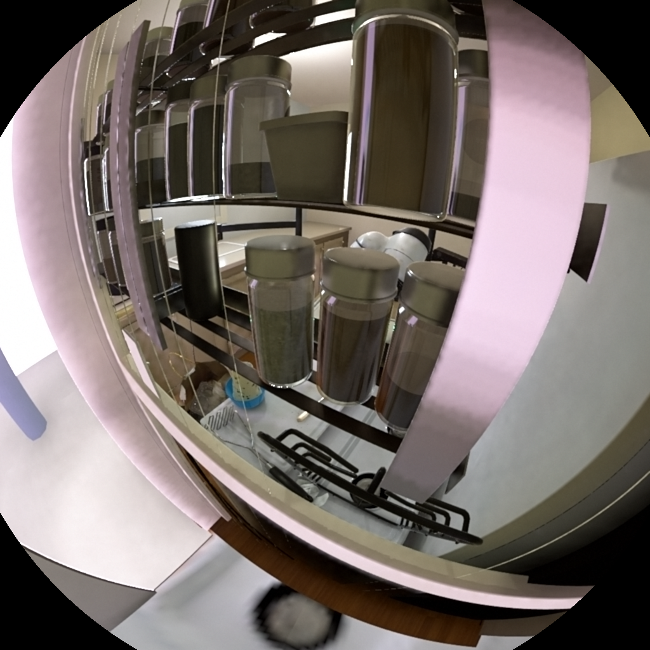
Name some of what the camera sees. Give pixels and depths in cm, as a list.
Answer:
- spice jar (352, 360): 14.6 cm

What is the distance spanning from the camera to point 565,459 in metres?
0.143

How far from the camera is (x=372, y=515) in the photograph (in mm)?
489

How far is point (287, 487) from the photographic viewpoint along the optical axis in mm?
478

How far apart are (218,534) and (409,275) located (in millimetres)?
1610

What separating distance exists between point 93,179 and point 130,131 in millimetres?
277

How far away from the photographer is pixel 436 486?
4.29 inches

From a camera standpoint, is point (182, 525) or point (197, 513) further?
point (182, 525)

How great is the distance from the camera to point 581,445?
5.05 inches

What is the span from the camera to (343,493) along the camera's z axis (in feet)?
1.780

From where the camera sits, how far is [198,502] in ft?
3.007

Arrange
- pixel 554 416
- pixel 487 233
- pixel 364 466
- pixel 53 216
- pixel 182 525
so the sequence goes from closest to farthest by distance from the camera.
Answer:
pixel 487 233
pixel 554 416
pixel 53 216
pixel 364 466
pixel 182 525

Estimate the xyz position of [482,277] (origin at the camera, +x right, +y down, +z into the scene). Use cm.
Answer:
(4.4, -1.4, 6.3)

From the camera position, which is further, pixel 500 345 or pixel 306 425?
pixel 306 425

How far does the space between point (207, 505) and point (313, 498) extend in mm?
914

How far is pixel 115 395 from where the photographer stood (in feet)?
1.694

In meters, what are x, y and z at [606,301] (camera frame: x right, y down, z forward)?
(0.282, -0.024, 0.147)

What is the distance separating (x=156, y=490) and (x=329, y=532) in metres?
1.675
